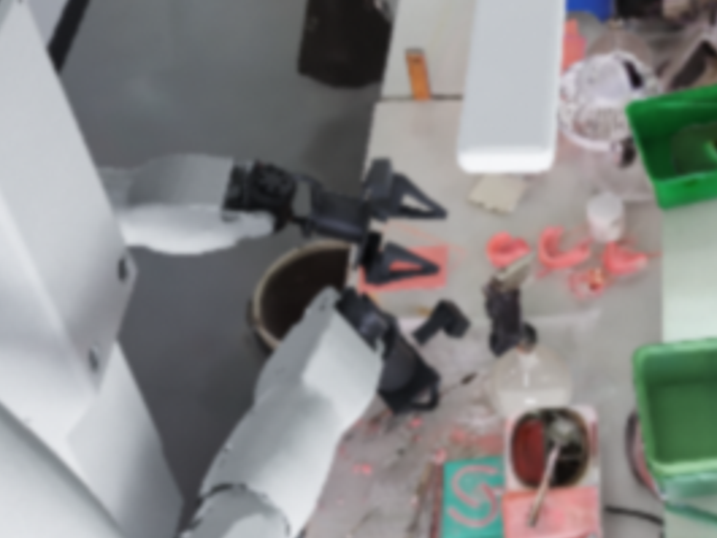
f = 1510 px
1. Please give distance of the spot at 342,63 from the green storage bin located at 656,128.
A) 0.5 m
B) 0.3 m
C) 1.6 m
D) 0.9 m
C)
2. how far behind the spot at 350,341, depth-wise, is the green storage bin located at 656,128?
A) 0.5 m
B) 0.3 m
B)
3. Measured from the camera, is the spot at 591,87 farther than the spot at 342,63?
A) No
B) Yes
A)
